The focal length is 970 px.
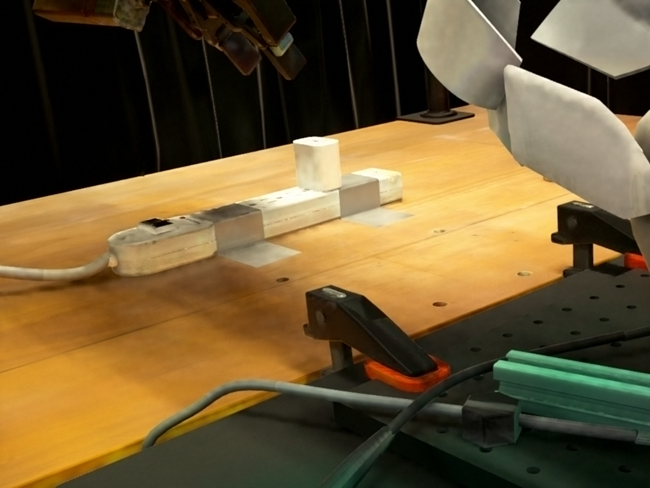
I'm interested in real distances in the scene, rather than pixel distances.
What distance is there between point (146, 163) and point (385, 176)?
1.224 feet

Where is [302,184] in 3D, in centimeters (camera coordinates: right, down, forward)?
(-2.0, -5.3, 87.0)

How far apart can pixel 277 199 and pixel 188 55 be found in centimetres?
38.8

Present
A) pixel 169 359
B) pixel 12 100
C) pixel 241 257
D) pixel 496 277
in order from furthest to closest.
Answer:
pixel 12 100 → pixel 241 257 → pixel 496 277 → pixel 169 359

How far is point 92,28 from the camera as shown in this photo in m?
1.076

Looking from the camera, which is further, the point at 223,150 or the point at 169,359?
the point at 223,150

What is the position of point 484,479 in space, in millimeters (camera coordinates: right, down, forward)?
(65, 95, 394)

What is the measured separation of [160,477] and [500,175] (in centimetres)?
63.1

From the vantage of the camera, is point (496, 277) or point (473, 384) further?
point (496, 277)

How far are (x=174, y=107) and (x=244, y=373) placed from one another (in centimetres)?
64.9

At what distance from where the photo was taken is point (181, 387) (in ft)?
1.794

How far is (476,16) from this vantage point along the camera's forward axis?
0.343m

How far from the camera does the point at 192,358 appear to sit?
0.587 m

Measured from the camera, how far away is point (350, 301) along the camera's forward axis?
0.515 metres

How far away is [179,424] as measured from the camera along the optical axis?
1.651ft

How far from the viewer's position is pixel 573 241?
66.0cm

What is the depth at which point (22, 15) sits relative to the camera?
1.040 meters
